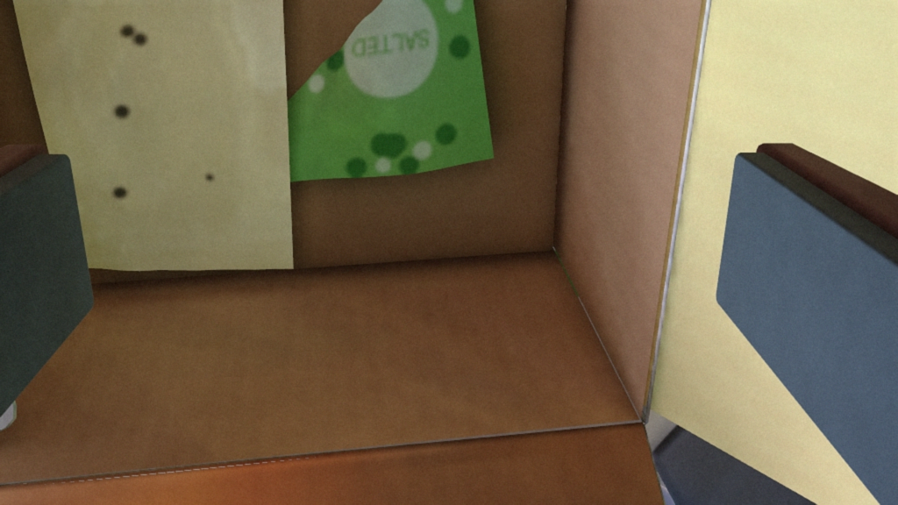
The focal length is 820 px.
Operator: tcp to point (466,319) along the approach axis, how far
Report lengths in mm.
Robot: Roughly 176 mm ahead of the tips.
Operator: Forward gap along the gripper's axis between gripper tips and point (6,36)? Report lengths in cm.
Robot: Estimated 19.0 cm.
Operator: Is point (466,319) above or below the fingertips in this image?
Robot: In the image, point (466,319) is below the fingertips.
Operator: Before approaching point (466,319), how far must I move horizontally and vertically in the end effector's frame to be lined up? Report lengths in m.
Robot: Move 0.019 m to the right and 0.106 m down.
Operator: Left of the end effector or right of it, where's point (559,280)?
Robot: Going by the photo, right.
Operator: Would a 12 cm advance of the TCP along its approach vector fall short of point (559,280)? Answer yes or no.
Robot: yes
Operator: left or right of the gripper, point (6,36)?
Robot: Left, that's it.
